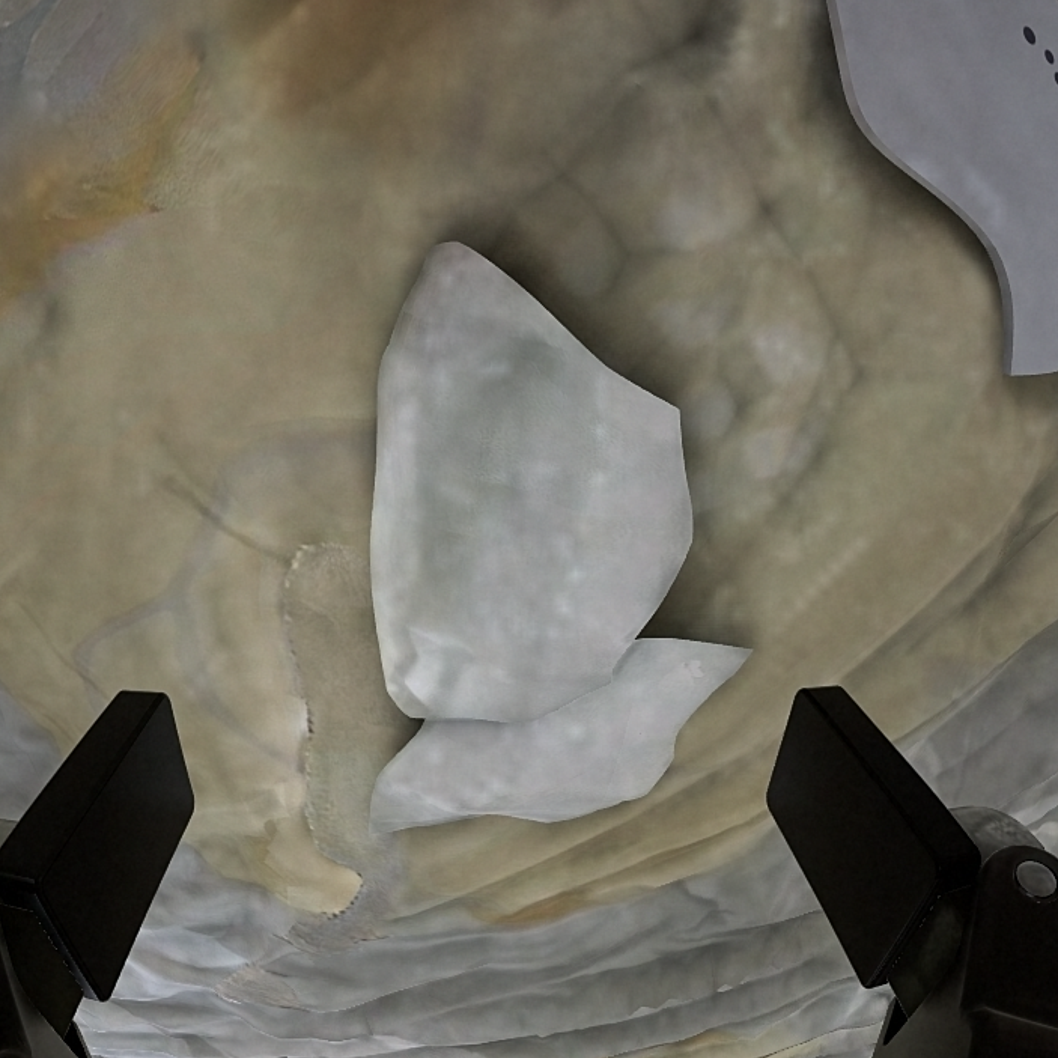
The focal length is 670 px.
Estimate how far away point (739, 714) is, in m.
0.19
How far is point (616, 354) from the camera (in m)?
0.16
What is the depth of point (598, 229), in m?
0.15
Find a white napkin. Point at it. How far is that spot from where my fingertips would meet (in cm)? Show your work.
Where the fingertips would meet: at (482, 704), depth ≈ 9.8 cm
White napkin: at (509, 611), depth ≈ 15.7 cm
Forward = object depth - fingertip depth = 15.7 - 9.8 = 5.9 cm
Right of the fingertips ≈ 0.9 cm
Down from the fingertips ≈ -0.7 cm
Straight-line distance = √(forward² + right² + down²) = √(5.9² + 0.9² + (-0.7)²) = 6.0 cm
